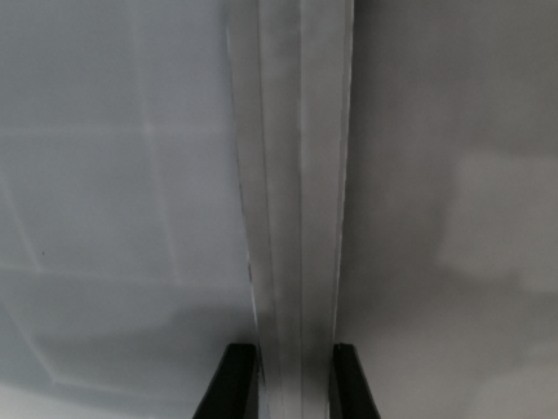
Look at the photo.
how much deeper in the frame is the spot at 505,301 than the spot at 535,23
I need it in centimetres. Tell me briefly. It's 4.6 cm farther away.
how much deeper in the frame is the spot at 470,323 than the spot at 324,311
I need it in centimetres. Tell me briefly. It's 3.1 cm farther away.
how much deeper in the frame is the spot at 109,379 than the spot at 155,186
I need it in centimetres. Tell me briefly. It's 4.4 cm farther away.
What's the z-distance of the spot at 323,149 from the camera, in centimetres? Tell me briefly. It's 6.5 cm away.
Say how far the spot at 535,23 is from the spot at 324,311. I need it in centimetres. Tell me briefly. About 6.9 cm apart.
